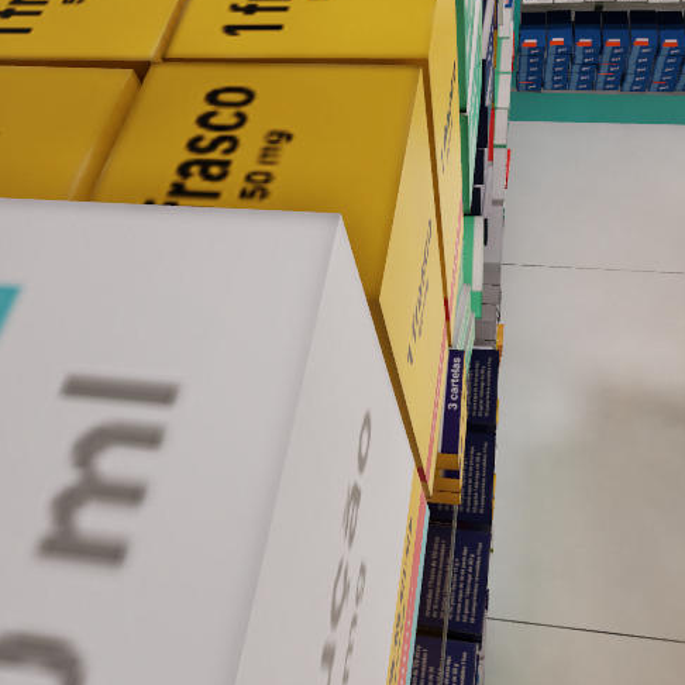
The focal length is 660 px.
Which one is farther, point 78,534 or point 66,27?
point 66,27

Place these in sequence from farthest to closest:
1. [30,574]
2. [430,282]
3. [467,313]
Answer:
[467,313], [430,282], [30,574]

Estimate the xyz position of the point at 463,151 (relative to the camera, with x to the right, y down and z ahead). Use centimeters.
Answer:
(3.0, -4.7, 15.7)

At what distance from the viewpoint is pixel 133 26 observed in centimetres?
9.8

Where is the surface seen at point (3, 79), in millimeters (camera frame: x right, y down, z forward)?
(-48, -37, 97)

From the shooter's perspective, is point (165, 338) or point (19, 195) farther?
point (19, 195)

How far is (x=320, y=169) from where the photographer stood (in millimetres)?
79

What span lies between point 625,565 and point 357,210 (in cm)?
123.3

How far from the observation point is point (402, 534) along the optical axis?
4.01 inches

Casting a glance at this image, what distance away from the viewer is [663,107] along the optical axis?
1521mm

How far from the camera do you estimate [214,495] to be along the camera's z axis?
4.3 centimetres

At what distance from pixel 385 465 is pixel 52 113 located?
65 millimetres

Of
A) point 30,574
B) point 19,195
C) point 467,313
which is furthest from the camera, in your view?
point 467,313

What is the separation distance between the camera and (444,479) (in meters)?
0.343

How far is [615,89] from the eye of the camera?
151.7cm

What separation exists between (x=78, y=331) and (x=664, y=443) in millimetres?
1337

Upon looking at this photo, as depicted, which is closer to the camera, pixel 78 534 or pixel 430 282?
pixel 78 534

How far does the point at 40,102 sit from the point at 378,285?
2.26 inches

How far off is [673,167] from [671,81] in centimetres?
20.1

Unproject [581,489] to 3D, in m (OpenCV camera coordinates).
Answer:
(0.450, 0.275, 1.199)

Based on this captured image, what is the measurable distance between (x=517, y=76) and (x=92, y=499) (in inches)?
66.40

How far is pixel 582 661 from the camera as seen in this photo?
3.524 feet

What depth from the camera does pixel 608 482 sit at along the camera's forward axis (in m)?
1.196
